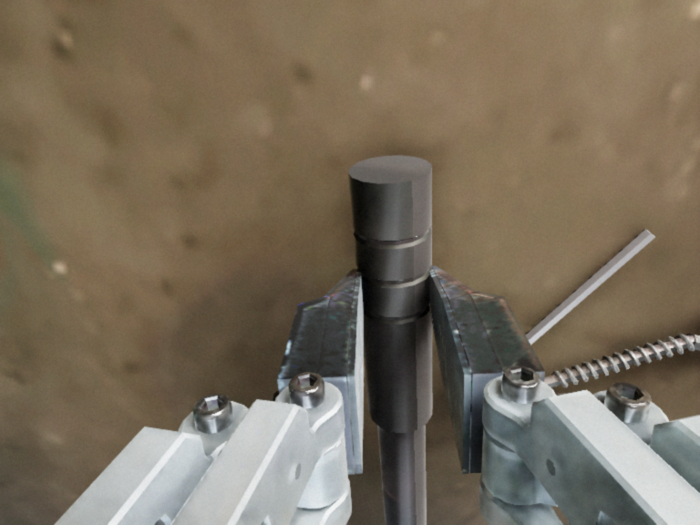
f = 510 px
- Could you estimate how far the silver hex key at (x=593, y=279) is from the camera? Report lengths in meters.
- Approximately 0.164 meters.
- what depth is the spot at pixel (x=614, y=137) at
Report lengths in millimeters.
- Approximately 145 millimeters.
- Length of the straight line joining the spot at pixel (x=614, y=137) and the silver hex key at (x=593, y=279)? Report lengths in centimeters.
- Approximately 4.5 centimeters.
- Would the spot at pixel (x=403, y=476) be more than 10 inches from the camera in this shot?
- No.
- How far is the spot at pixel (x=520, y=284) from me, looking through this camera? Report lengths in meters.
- Approximately 0.170 meters.
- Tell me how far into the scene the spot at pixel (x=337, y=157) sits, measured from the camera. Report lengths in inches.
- Approximately 5.9 inches.
